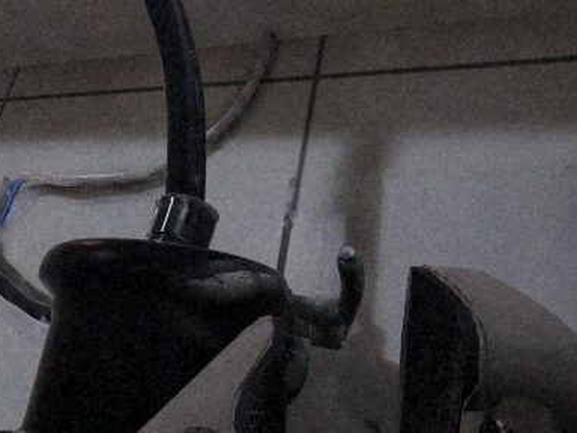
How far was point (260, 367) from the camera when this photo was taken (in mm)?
86

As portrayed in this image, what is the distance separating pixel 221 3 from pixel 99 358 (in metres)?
0.27

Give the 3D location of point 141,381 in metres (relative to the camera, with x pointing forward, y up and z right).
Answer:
(0.149, -0.051, -0.045)

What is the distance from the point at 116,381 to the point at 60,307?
0.04 metres

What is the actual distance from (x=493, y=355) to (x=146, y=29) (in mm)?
383

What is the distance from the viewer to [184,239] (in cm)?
19.0

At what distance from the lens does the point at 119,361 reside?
150mm

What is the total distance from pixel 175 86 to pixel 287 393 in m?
0.17

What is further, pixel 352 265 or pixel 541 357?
pixel 352 265

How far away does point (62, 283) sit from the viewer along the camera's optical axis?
0.16 meters

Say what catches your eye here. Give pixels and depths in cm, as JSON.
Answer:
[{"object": "black power cord", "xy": [11, 289], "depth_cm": 33.2}]

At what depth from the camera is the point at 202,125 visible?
21.0 cm

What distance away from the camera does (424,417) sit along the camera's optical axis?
0.09 metres

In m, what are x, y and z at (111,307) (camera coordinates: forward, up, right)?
(0.155, -0.029, -0.057)

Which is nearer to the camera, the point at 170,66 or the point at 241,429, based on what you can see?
the point at 241,429

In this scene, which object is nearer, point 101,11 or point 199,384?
point 199,384

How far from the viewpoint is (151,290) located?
154 millimetres

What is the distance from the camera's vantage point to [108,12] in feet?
1.20
